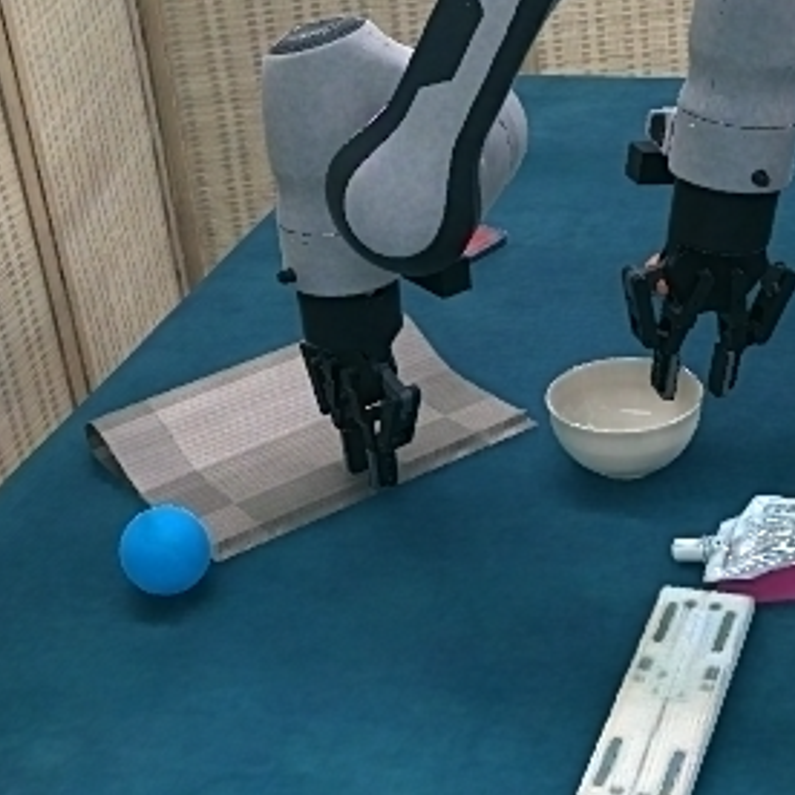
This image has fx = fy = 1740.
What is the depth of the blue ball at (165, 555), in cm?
121.8
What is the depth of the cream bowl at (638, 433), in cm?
127.3
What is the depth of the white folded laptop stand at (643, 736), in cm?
108.1
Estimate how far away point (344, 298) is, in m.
1.231
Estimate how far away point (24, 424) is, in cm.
196.9
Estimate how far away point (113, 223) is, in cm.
223.8
